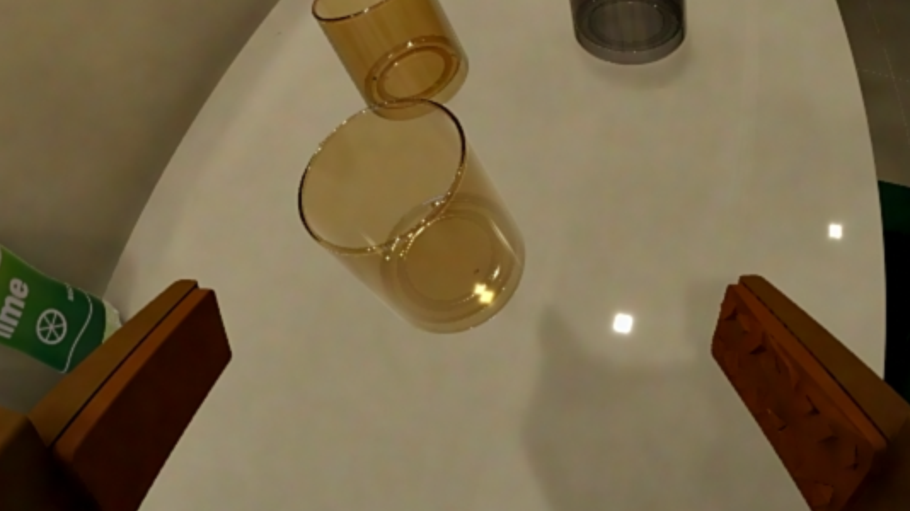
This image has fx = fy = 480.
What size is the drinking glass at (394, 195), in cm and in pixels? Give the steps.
Real size ≈ 10.8 cm
Edges: (349, 117), (471, 328)
Size in the image = √((471 − 349)² + (328 − 117)²) = 244 px
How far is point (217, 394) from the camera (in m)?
0.259
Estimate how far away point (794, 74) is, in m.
0.242
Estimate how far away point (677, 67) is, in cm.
26.8
